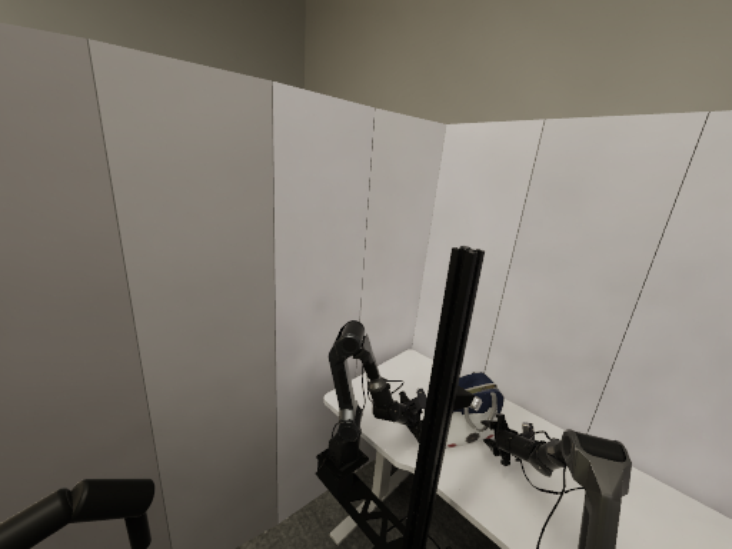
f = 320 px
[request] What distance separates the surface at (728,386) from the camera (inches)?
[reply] 35.1 in
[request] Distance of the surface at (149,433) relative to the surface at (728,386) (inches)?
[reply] 67.9 in
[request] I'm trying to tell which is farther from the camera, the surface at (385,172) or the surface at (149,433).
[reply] the surface at (385,172)
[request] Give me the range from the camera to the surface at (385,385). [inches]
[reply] 35.1 in
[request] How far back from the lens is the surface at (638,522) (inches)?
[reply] 35.0 in
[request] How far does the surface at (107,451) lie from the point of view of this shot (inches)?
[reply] 38.1 in
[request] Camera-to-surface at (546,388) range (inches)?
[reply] 48.6 in
